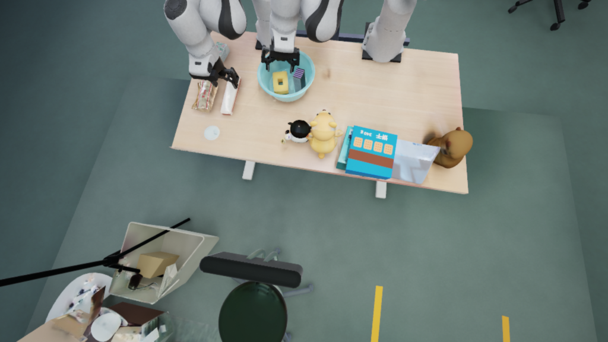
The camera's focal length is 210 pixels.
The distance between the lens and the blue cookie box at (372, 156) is 688 mm.
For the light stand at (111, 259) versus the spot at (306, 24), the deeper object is the light stand at (111, 259).
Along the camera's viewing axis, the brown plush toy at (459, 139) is 668 mm out.
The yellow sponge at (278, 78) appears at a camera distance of 904 mm.
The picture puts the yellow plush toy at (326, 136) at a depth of 681 mm.
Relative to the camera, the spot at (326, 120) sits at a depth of 667 mm.
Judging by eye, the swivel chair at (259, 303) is 897 mm from the camera.
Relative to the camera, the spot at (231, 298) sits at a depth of 908 mm.
